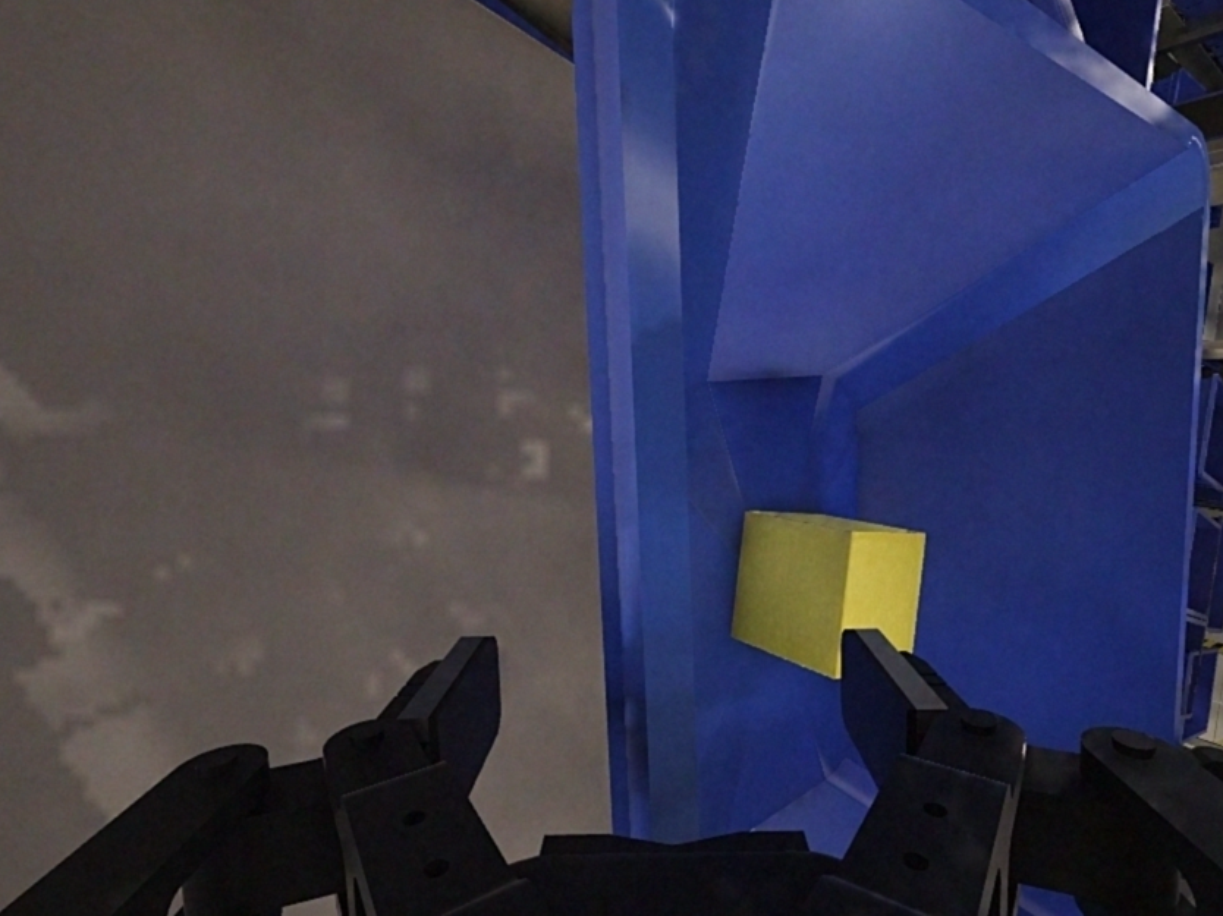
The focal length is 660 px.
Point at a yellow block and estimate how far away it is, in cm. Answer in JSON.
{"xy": [795, 588], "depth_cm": 27.9}
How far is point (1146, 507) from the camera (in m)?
0.327
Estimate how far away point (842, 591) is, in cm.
26.1
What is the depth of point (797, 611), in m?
0.277
